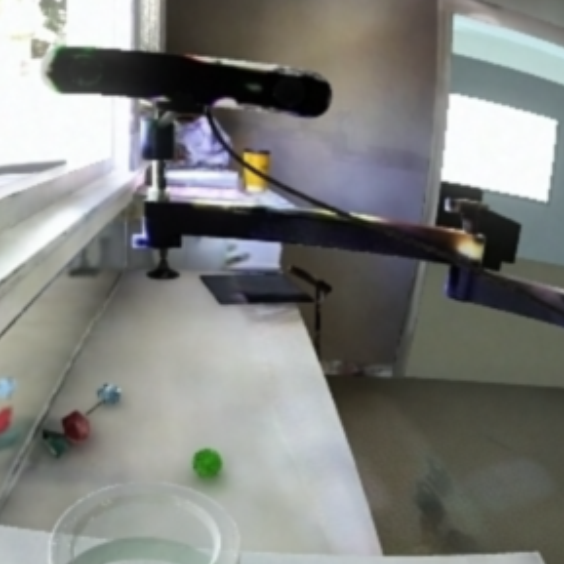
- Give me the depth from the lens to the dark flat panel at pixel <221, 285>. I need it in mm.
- 1364 mm
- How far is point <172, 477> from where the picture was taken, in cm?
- 62.4 cm
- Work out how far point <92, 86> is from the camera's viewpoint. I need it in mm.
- 281 mm
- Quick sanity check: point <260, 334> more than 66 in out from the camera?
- nope
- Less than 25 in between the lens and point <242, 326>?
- nope
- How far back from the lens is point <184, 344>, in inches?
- 40.0 in
